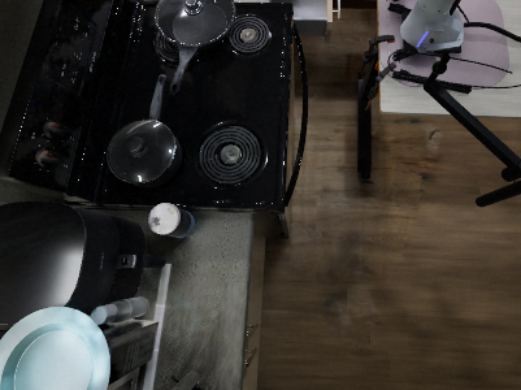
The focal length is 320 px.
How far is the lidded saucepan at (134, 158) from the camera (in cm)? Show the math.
Real size ≈ 19.0 cm
Edge pixels: (117, 176), (166, 126)
Apparent size = √((166 - 117)² + (176 - 126)²) = 70 px
Distance from the camera = focal length · real size / apparent size = 320 · 19.0 / 70 = 86.9 cm
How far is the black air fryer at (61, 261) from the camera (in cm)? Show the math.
Real size ≈ 22.1 cm
Edge pixels: (61, 202), (61, 306)
Apparent size = 306 - 202 = 104 px
Distance from the camera = focal length · real size / apparent size = 320 · 22.1 / 104 = 68.0 cm
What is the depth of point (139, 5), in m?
1.186
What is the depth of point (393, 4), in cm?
124.3
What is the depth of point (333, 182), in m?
1.921
